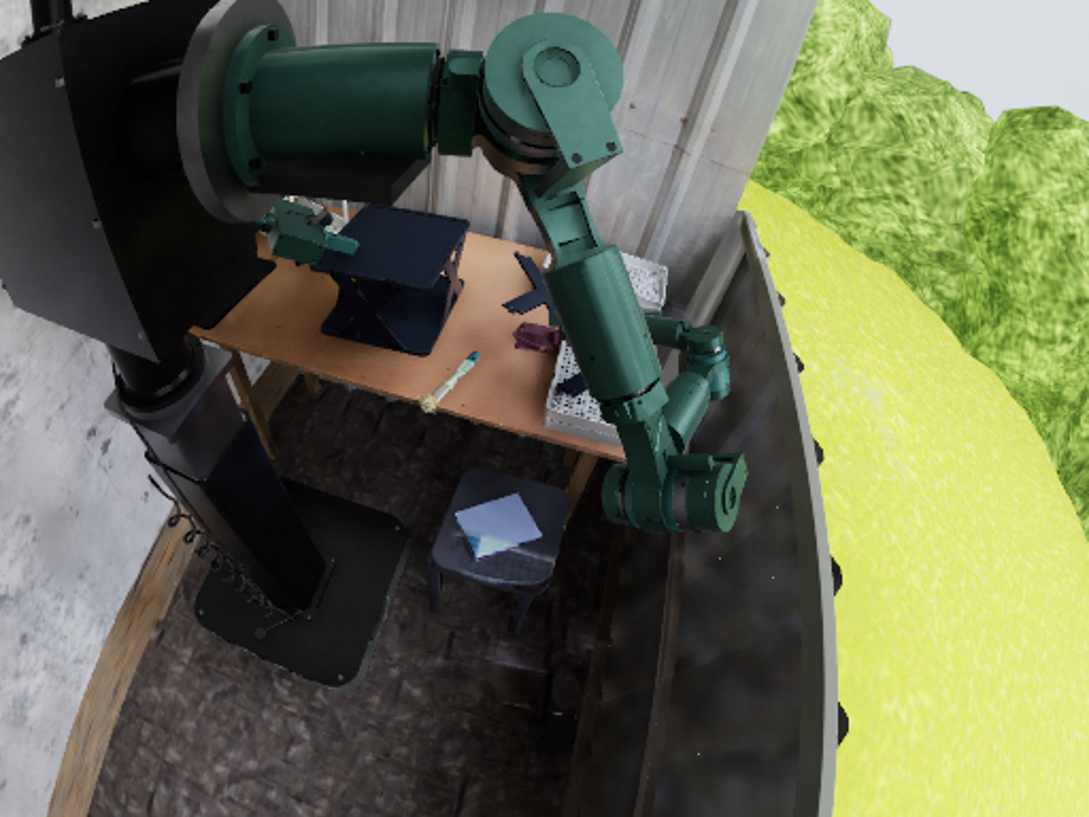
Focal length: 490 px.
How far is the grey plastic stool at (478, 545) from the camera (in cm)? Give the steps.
True size ≈ 29.2 cm
Opposite edges: (436, 534), (554, 565)
Size in pixels = √((554 - 436)² + (565 - 534)²) = 122 px
Distance from the camera = focal length · true size / size in pixels = 490 · 29.2 / 122 = 117.3 cm
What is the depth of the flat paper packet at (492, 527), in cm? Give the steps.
True size ≈ 16.5 cm
Opposite edges: (466, 536), (529, 515)
Size in pixels = √((529 - 466)² + (536 - 515)²) = 66 px
Distance from the camera = focal length · true size / size in pixels = 490 · 16.5 / 66 = 122.5 cm
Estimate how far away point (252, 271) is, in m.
1.025
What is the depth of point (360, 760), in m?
1.070
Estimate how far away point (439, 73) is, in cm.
24.4
